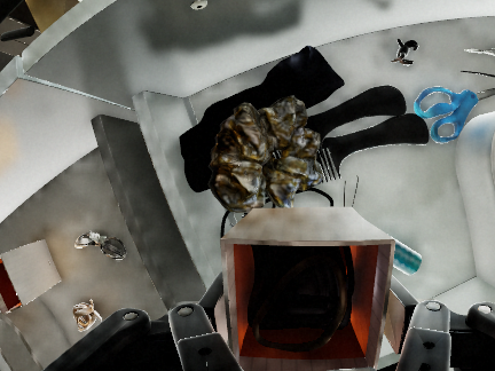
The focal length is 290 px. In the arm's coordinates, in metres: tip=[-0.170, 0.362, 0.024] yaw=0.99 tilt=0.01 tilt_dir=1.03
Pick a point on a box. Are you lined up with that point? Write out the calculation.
Box: at (9, 273)
Going straight down, the gripper lands at: (302, 278)
Offset right in the picture ≈ -0.357 m
Offset up in the picture ≈ -0.049 m
Picture right, in the arm's axes = (cos(yaw), sin(yaw)) = (cos(0.99), sin(0.99)) = (0.549, 0.836)
Picture up, in the arm's axes = (-sin(yaw), cos(yaw)) = (-0.836, 0.549)
Move = offset right × picture right + offset up × picture up = -0.357 × (0.549, 0.836) + (-0.049) × (-0.836, 0.549) = (-0.155, -0.325) m
Goal = tip + move = (-0.170, 0.362) + (-0.155, -0.325) = (-0.325, 0.037) m
Distance to move = √((-0.155)² + (-0.325)²) = 0.360 m
Lined up (within 0.02 m)? 0.360 ≥ 0.02, so no
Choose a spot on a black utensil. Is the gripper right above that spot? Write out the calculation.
Black utensil: at (383, 133)
Going straight down, the gripper lands at: (302, 278)
Offset right in the picture ≈ 0.091 m
Offset up in the picture ≈ 0.094 m
Picture right, in the arm's axes = (cos(yaw), sin(yaw)) = (cos(0.99), sin(0.99)) = (0.549, 0.836)
Picture up, in the arm's axes = (-sin(yaw), cos(yaw)) = (-0.836, 0.549)
Move = offset right × picture right + offset up × picture up = 0.091 × (0.549, 0.836) + 0.094 × (-0.836, 0.549) = (-0.029, 0.128) m
Goal = tip + move = (-0.170, 0.362) + (-0.029, 0.128) = (-0.199, 0.490) m
Distance to move = √((-0.029)² + 0.128²) = 0.131 m
Lined up (within 0.02 m)? 0.131 ≥ 0.02, so no
